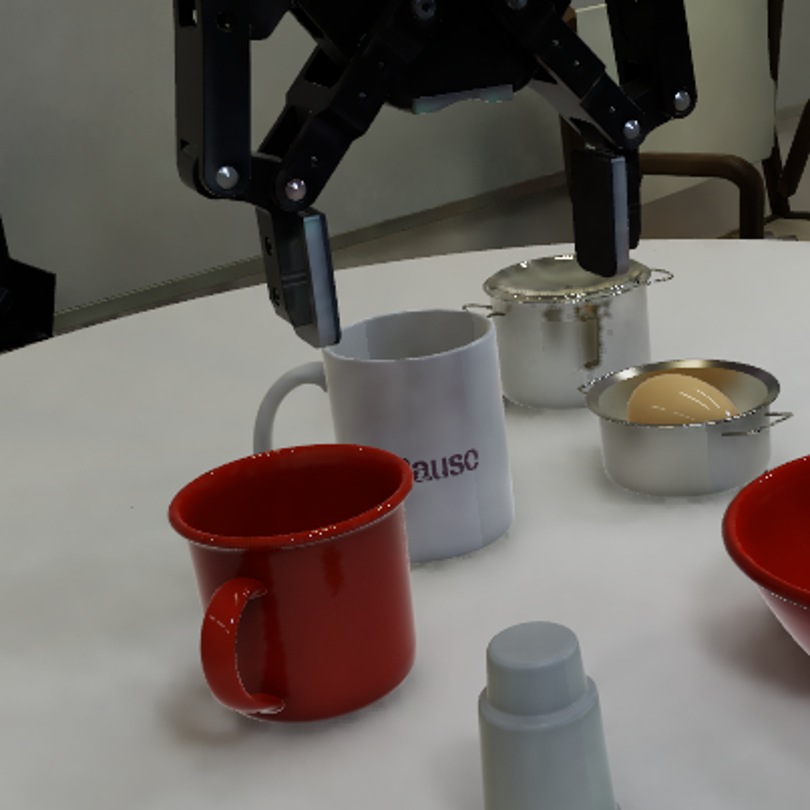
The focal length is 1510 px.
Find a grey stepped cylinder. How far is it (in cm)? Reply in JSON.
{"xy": [551, 802], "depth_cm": 46.3}
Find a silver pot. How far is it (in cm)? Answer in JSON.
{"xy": [660, 465], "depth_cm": 73.2}
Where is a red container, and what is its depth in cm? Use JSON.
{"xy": [294, 589], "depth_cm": 54.3}
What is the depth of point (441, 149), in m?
2.21
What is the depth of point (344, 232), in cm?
209.6
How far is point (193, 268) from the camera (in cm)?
193.1
